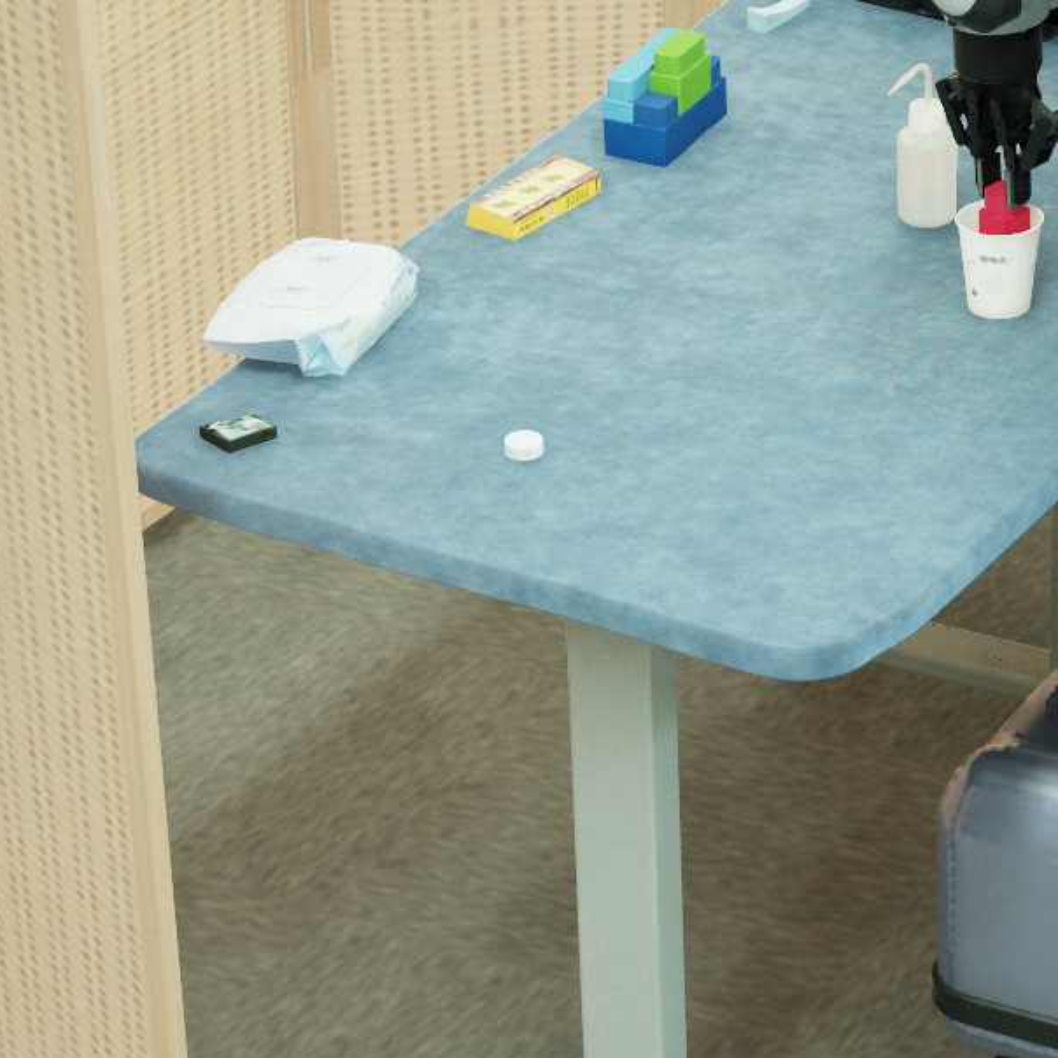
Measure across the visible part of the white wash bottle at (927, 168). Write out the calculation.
Real size ≈ 8.5 cm
Endpoints: (927, 135), (927, 227)
Size in the image = 227 - 135 = 92 px
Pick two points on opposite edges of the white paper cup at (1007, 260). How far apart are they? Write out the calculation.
Real size ≈ 6.3 cm
Endpoints: (961, 257), (1035, 263)
Size in the image = √((1035 - 961)² + (263 - 257)²) = 74 px
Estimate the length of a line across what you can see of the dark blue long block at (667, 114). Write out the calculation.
Real size ≈ 6.4 cm
Endpoints: (652, 91), (688, 147)
Size in the image = √((688 - 652)² + (147 - 91)²) = 67 px
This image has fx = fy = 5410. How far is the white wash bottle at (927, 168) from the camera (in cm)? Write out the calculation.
Distance = focal length · real size / size in the image = 5410 · 8.5 / 92 = 499.8 cm
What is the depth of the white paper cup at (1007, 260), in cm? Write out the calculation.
Distance = focal length · real size / size in the image = 5410 · 6.3 / 74 = 460.6 cm
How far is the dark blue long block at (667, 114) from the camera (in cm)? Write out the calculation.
Distance = focal length · real size / size in the image = 5410 · 6.4 / 67 = 516.8 cm
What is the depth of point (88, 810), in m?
4.46
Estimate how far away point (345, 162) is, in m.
6.00
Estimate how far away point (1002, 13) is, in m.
4.36
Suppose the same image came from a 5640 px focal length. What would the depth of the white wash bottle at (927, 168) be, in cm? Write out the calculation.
Distance = focal length · real size / size in the image = 5640 · 8.5 / 92 = 521.1 cm
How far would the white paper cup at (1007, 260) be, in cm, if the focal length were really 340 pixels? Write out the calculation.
Distance = focal length · real size / size in the image = 340 · 6.3 / 74 = 28.9 cm
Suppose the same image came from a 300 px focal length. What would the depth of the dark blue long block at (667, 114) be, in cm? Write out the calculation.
Distance = focal length · real size / size in the image = 300 · 6.4 / 67 = 28.7 cm
